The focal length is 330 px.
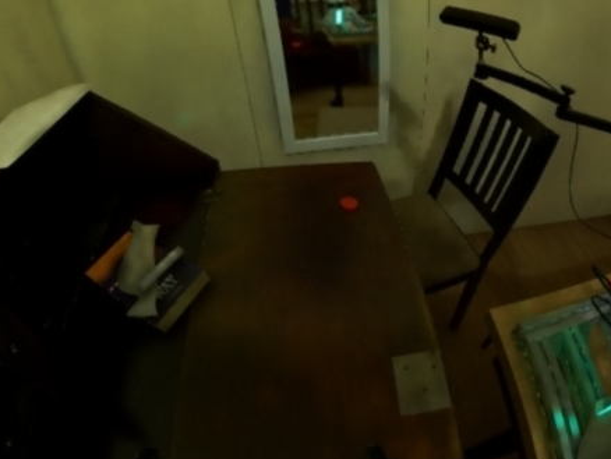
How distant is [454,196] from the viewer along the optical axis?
140.2 cm

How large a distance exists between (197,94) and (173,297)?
0.81m

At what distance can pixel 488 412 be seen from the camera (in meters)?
0.97

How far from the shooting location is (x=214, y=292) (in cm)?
46.2

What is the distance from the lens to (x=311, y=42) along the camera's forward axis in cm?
89.9

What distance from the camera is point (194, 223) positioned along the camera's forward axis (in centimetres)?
56.9

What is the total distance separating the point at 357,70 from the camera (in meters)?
0.97

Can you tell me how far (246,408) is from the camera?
13.51 inches

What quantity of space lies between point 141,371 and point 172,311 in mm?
93

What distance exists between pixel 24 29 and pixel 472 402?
1886 millimetres

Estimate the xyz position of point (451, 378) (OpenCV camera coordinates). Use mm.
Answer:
(560, 543, 1087)

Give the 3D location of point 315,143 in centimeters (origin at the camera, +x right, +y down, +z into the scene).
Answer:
(4.1, -30.1, 114.5)

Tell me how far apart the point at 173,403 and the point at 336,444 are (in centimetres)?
19.7

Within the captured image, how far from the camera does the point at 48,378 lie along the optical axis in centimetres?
28.4

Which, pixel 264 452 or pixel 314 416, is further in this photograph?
pixel 314 416

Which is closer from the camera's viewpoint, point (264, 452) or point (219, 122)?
point (264, 452)

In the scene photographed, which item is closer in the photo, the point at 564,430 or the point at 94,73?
the point at 564,430
